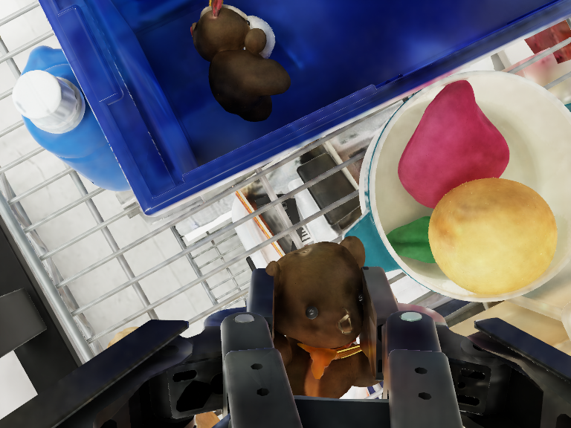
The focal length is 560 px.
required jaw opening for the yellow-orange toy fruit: 6.4cm.
